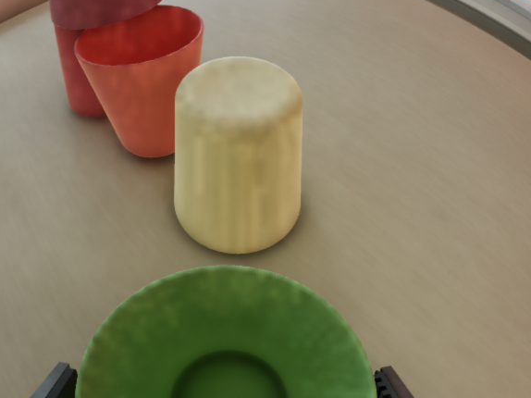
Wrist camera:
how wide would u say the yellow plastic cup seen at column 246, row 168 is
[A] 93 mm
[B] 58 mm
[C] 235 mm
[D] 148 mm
[B]
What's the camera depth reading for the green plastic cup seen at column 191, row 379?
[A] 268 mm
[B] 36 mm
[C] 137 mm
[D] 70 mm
[C]
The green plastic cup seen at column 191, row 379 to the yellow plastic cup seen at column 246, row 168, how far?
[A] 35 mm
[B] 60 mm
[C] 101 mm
[C]
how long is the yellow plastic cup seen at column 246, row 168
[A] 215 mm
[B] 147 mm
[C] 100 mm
[C]
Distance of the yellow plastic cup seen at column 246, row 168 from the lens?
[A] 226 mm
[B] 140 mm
[B]
